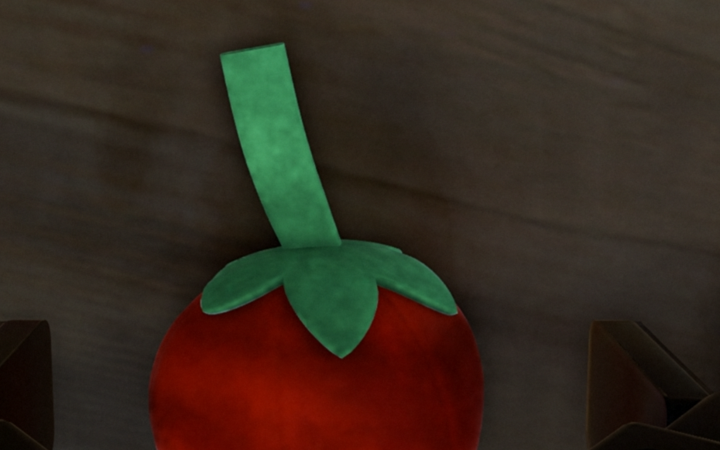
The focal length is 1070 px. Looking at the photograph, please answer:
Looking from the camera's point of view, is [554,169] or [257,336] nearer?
[257,336]

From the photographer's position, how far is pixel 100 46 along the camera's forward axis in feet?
0.581

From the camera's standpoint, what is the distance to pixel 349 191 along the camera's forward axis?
18.7cm

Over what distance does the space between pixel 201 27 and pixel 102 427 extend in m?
0.080

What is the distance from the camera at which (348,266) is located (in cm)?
16.0

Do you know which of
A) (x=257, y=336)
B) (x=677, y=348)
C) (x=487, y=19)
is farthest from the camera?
(x=677, y=348)

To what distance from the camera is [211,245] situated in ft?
0.625

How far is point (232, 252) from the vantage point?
0.191 meters

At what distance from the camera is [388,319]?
0.514ft

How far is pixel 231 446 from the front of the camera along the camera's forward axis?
0.495ft

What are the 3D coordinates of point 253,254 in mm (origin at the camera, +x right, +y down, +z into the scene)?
(-17, 5, 170)

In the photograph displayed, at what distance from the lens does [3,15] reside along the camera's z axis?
6.88 inches

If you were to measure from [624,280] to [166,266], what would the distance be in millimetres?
83

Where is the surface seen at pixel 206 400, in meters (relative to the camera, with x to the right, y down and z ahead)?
(-0.022, 0.025, 0.153)

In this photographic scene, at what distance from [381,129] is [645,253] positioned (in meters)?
0.053

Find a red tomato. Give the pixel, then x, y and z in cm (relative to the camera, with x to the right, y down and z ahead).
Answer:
(226, 399), at (-1.9, 2.5, 15.1)
